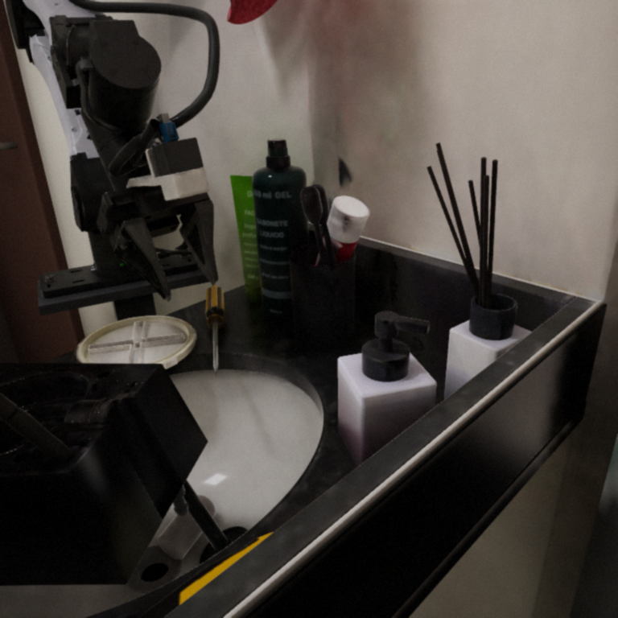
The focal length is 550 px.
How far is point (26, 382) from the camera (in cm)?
43.3
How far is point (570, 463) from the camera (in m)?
0.492
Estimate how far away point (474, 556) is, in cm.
62.3
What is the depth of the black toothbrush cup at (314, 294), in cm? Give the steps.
Actual span ≈ 6.3 cm
Edge pixels: (292, 294), (354, 294)
Span in pixels = 354 - 292 = 62 px
Distance = focal length · actual span / span in pixels = 550 · 6.3 / 62 = 55.9 cm
